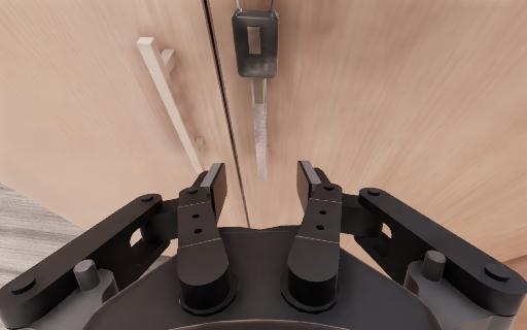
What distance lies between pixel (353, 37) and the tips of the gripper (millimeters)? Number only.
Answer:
103
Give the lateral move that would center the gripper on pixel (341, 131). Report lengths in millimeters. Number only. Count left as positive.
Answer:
-71
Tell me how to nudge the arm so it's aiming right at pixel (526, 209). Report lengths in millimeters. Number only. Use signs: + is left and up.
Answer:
(-303, -85)
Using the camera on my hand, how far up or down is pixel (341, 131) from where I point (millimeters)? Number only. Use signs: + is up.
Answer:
+13
